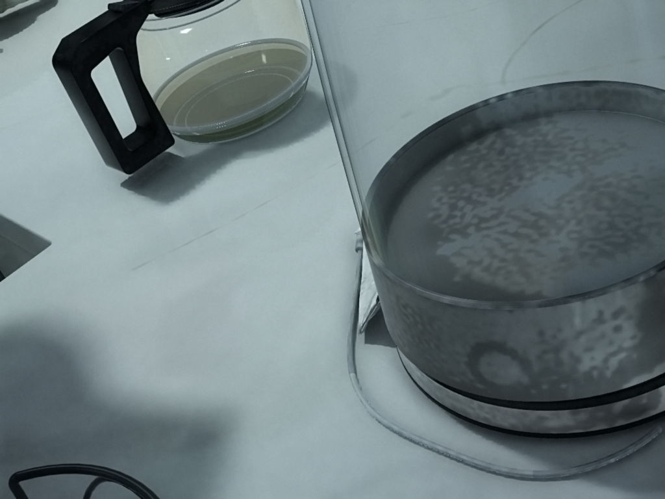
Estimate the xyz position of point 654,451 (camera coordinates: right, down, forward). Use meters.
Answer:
(0.120, 0.075, 0.345)

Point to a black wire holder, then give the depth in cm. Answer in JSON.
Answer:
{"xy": [54, 469], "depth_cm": 30.6}

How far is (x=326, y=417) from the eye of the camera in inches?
16.04

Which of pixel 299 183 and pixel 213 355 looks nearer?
pixel 213 355

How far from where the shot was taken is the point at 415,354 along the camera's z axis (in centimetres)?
37.6

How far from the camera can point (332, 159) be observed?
0.578 metres

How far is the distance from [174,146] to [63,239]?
0.351ft

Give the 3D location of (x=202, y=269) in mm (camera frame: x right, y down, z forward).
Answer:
(-74, 12, 525)

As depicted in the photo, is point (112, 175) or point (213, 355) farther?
point (112, 175)

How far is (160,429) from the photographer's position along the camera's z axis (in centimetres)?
43.2

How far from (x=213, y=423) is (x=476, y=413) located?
0.124 m

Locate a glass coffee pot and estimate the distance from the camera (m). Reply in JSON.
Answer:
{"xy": [224, 47], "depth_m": 0.585}

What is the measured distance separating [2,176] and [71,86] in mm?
156

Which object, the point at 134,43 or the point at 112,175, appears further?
the point at 112,175

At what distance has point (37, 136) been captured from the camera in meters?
0.741

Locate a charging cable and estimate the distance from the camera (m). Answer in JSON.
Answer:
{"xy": [579, 468], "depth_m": 0.345}

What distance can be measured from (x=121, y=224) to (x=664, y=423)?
0.363 meters

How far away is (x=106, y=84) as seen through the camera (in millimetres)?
784

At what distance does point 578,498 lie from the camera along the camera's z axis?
0.338 metres

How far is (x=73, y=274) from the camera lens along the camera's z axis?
56.2 centimetres
